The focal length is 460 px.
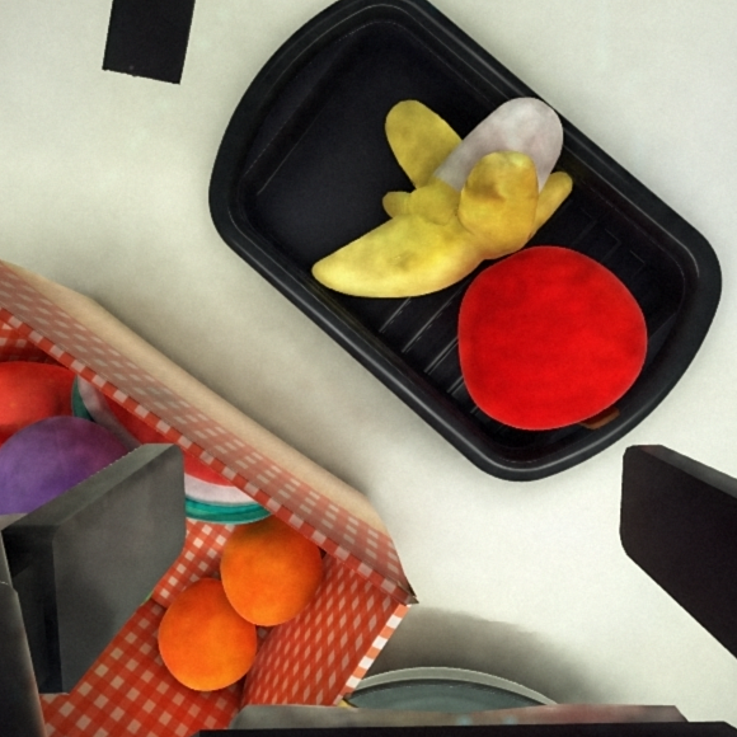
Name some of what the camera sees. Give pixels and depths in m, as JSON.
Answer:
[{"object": "plush banana", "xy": [449, 240], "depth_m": 0.208}, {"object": "orange toy", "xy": [191, 648], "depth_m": 0.244}, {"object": "red plush toy", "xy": [577, 352], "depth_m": 0.171}]

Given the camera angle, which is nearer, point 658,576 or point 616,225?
point 658,576

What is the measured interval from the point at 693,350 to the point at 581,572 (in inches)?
5.43

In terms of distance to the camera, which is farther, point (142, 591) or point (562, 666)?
point (562, 666)

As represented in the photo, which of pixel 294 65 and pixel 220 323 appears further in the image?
pixel 220 323

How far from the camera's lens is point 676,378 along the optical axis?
0.731 ft

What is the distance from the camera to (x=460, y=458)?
0.883 ft

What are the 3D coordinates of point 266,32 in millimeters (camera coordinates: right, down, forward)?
(-58, -190, 259)

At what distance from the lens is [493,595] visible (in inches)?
10.83

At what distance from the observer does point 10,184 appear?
0.287m

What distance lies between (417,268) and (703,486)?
16.1cm

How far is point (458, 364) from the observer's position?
0.261 meters

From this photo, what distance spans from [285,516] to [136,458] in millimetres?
107

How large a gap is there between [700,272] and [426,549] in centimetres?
20.4

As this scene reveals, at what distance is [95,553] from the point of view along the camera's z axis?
63 millimetres

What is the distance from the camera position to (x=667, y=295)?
0.238 metres

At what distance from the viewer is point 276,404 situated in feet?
0.919

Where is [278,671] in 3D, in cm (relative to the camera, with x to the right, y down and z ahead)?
(-4.7, 15.8, 24.6)
